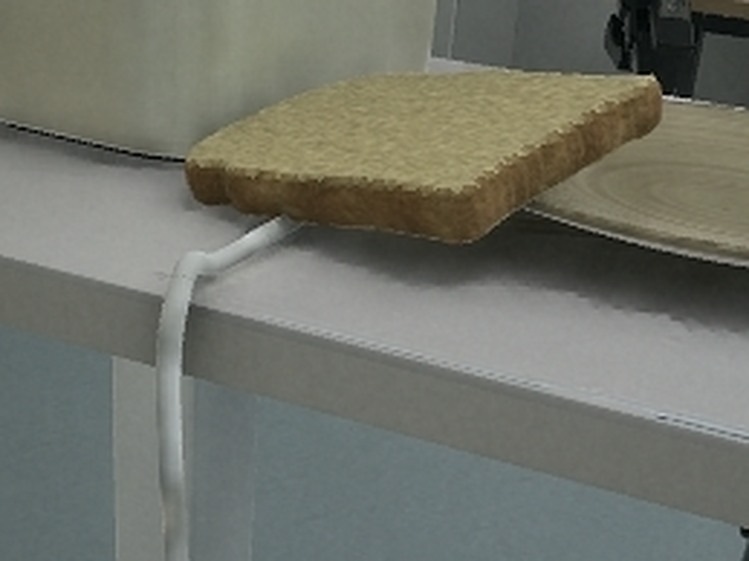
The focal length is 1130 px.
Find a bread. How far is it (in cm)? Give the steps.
Location: (513, 125)
Edge pixels: (188, 156), (610, 156)
Apparent span = 610 - 188 = 422 px
Actual span ≈ 15.8 cm
Distance = focal length · actual span / apparent span = 1130 · 15.8 / 422 = 42.3 cm
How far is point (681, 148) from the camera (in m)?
0.574
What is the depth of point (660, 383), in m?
0.316
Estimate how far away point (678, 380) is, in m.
0.319
